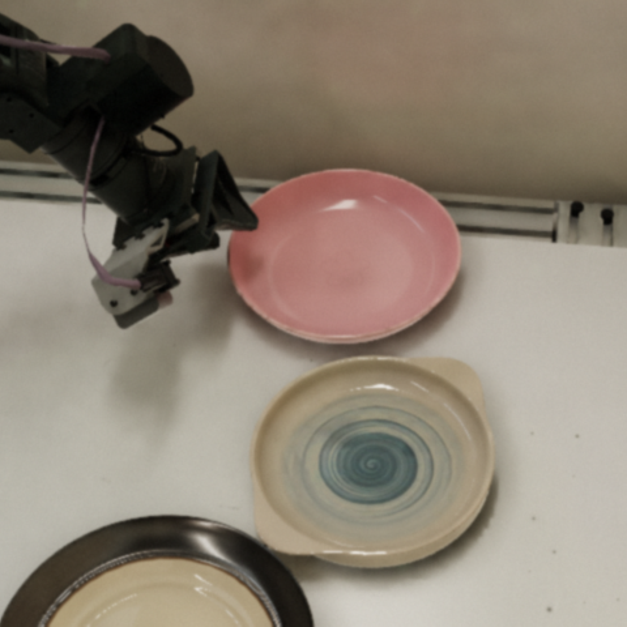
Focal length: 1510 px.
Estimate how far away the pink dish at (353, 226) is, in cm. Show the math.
Real size ≈ 20.0 cm
Edges: (227, 256), (461, 256)
Size in the image = 461 - 227 = 234 px
Distance from the camera = focal length * real size / size in the image = 1510 * 20.0 / 234 = 129.1 cm
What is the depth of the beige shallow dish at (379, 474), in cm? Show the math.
Real size ≈ 18.7 cm
Edges: (249, 461), (495, 461)
Size in the image = 495 - 249 = 246 px
Distance from the camera = focal length * real size / size in the image = 1510 * 18.7 / 246 = 114.8 cm
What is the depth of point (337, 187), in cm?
135.7
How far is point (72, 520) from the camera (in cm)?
115.1
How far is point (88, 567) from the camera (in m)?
1.098
